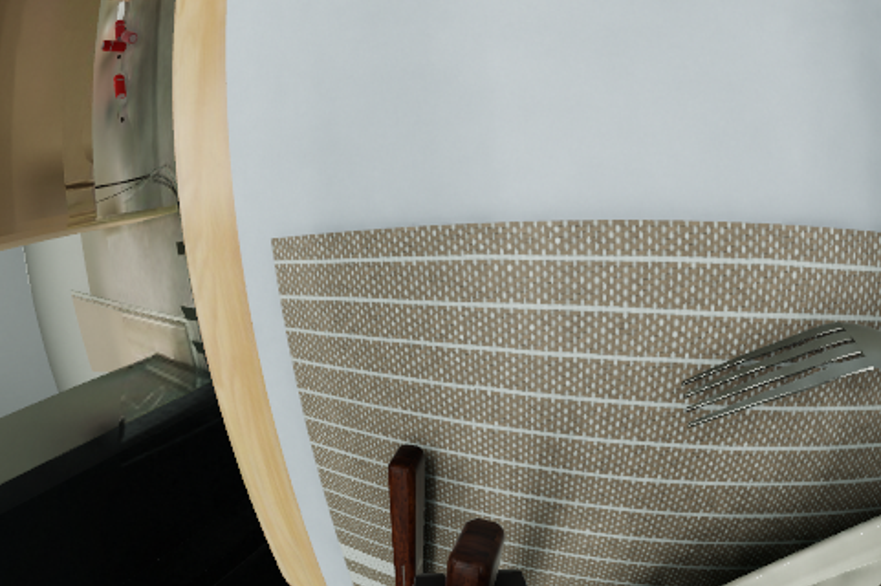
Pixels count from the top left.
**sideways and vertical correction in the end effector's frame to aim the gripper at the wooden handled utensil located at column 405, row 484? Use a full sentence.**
The sideways and vertical offset from the gripper's axis to the wooden handled utensil located at column 405, row 484 is 17 millimetres to the left and 15 millimetres up.

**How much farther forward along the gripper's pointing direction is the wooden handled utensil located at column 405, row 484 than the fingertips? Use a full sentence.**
For the fingertips to be even with the wooden handled utensil located at column 405, row 484, the arm must advance 34 millimetres.

